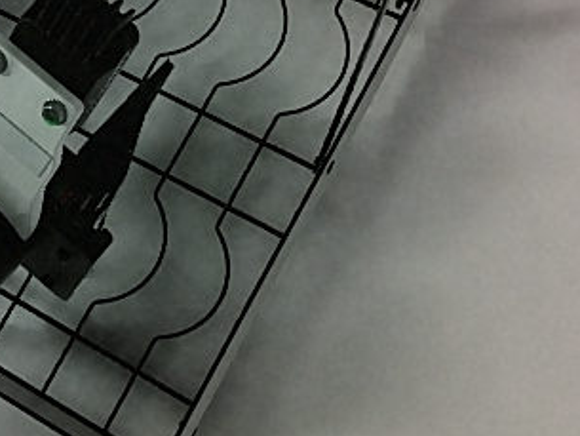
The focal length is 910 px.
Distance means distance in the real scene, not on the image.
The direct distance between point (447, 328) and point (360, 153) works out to 10cm.
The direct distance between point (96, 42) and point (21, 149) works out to 4cm.
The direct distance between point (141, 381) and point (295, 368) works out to 8cm.
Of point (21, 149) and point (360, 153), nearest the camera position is point (21, 149).
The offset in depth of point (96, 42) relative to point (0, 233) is -5cm.
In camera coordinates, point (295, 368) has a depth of 46cm.
